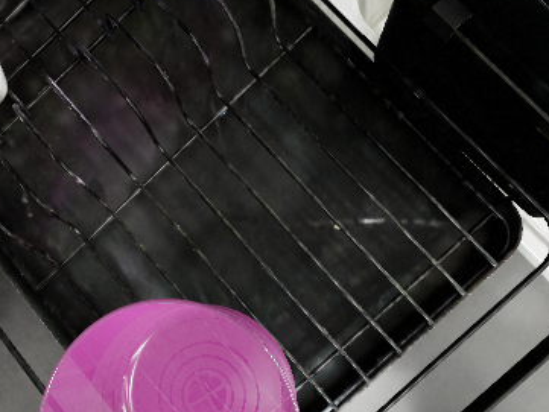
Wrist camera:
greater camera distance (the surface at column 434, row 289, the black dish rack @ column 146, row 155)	the black dish rack @ column 146, row 155
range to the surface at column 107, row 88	30.0 cm
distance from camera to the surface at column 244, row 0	27.8 cm
